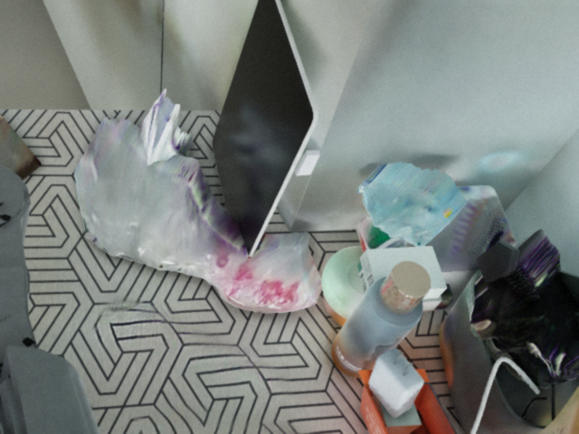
Seen from the camera, which is farther off, the black rectangular panel at [274, 86] or the crumpled sheet at [160, 120]?
A: the crumpled sheet B: the black rectangular panel

A

What's the distance from my viewpoint to the spot at pixel [431, 12]?
A: 18.5 in B: 30.9 in

A

The spot at pixel [65, 426] vs the spot at pixel [238, 127]: is the first one nearer the camera?
A: Yes B: No

A

For this image, determine the depth of the spot at pixel [71, 118].
A: 29.6 in B: 43.2 in

A

At what distance from the camera does the spot at pixel [59, 127] appear?
A: 64.1 in B: 29.2 in

B

